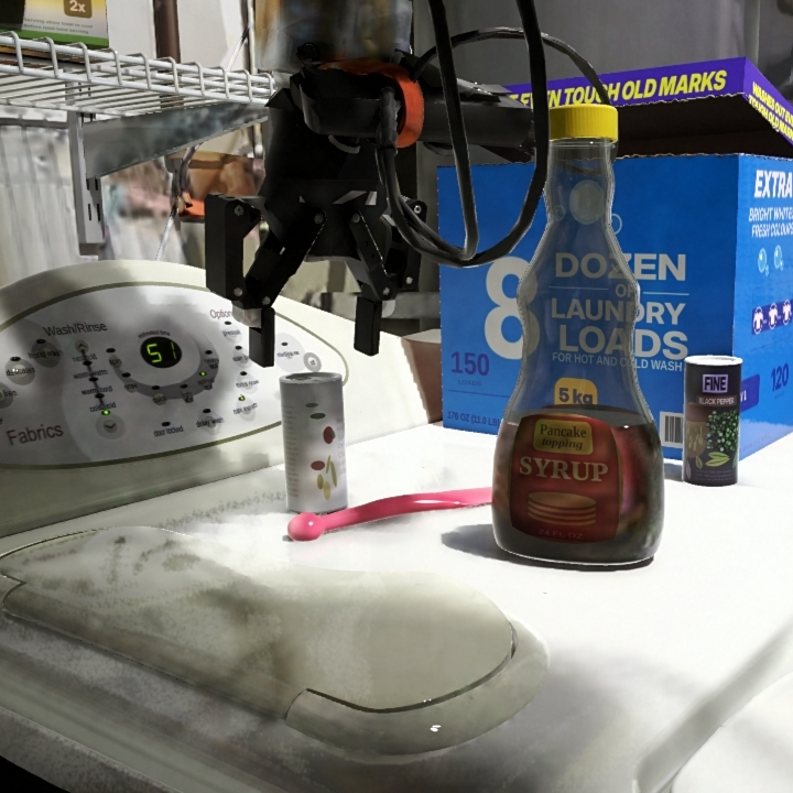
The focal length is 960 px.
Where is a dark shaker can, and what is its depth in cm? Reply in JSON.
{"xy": [708, 432], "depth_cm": 68.7}
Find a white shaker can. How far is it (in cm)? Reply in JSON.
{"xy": [325, 492], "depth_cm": 63.0}
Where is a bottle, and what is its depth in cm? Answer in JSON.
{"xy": [580, 427], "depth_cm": 51.3}
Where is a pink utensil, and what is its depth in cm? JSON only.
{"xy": [316, 527], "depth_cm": 57.8}
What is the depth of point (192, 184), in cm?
114.0
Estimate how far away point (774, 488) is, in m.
0.69
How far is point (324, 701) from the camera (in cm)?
36.1
